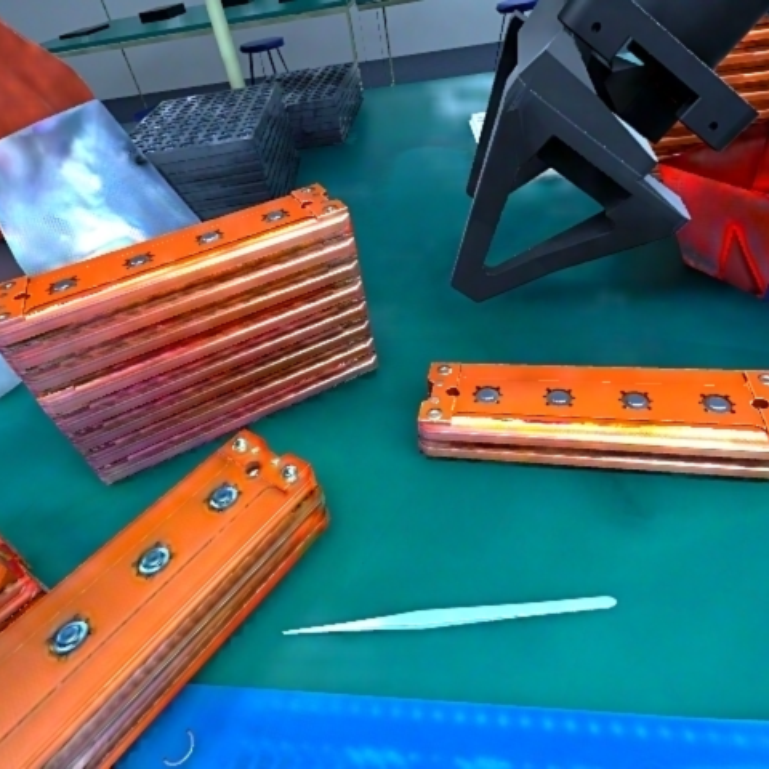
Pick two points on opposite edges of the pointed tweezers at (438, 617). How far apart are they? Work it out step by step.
Actual size ≈ 14.1 cm
Endpoints: (305, 632), (613, 598)
Size in pixels = √((613 - 305)² + (632 - 598)²) = 310 px
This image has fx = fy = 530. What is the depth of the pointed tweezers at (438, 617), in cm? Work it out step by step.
Distance = focal length · actual size / size in pixels = 530 · 14.1 / 310 = 24.1 cm
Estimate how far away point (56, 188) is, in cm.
48.2
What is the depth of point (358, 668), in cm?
23.3
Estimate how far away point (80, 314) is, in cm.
26.6
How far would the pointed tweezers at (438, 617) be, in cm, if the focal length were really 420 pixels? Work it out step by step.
Distance = focal length · actual size / size in pixels = 420 · 14.1 / 310 = 19.1 cm
